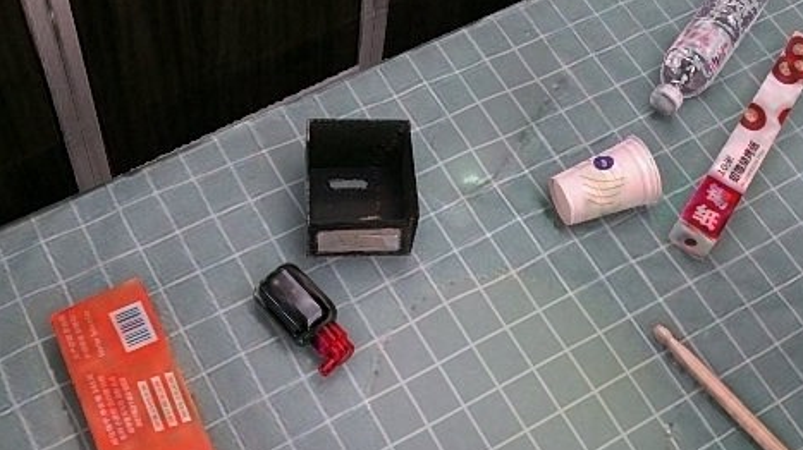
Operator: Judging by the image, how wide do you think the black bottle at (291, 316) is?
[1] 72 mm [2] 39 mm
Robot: 1
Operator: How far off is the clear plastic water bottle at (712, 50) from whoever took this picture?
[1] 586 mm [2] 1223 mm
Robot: 2
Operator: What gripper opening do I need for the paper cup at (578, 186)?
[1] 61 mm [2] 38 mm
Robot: 1
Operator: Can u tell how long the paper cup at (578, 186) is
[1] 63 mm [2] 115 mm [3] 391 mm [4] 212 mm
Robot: 2
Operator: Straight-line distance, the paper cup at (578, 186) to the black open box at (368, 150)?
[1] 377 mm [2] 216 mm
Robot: 2
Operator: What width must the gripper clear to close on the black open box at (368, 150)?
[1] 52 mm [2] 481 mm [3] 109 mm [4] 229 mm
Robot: 3
